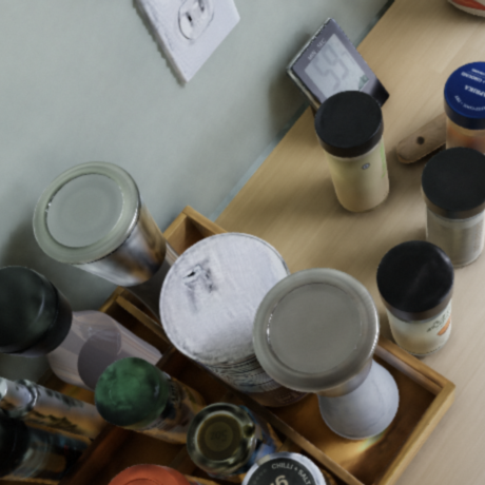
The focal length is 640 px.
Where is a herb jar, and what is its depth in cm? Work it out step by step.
Position in the image: (165, 415)
Opposite edges: (131, 430), (163, 372)
Size in pixels = √((163 - 131)² + (430 - 372)²) = 66 px
Physical size ≈ 4.3 cm
Depth = focal length × physical size / size in pixels = 640 × 4.3 / 66 = 41.7 cm
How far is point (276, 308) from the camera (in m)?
0.325
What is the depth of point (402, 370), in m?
0.488
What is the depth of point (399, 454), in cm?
43.3
